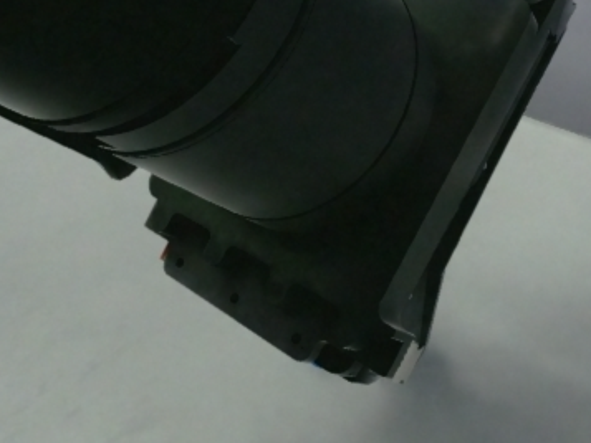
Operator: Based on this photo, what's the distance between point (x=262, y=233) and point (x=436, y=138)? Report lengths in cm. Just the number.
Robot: 4
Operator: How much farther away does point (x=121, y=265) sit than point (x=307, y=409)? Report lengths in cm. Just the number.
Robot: 7
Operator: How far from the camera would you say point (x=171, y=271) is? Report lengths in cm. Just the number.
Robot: 18
